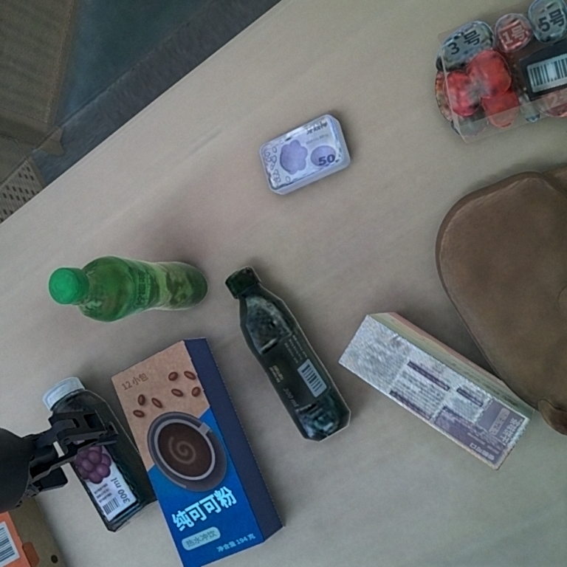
camera depth of the green drink bottle at x=107, y=301: 627 millimetres.
the small box at x=309, y=148 z-depth: 702 millimetres.
farther target (the surface at x=35, y=523, the surface at x=375, y=95): The surface at x=35, y=523.
